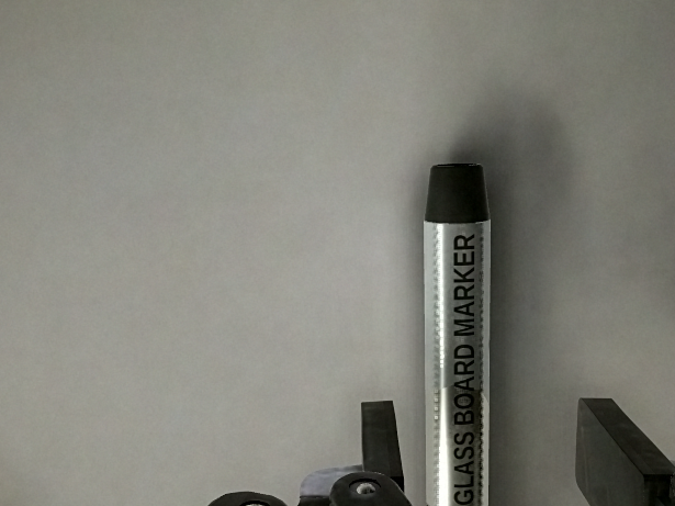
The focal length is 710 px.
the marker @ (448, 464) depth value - 169 millimeters.
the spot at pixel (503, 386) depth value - 184 millimeters.
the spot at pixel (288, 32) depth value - 165 millimeters.
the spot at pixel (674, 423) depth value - 186 millimeters.
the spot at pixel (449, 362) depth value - 165 millimeters.
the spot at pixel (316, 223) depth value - 174 millimeters.
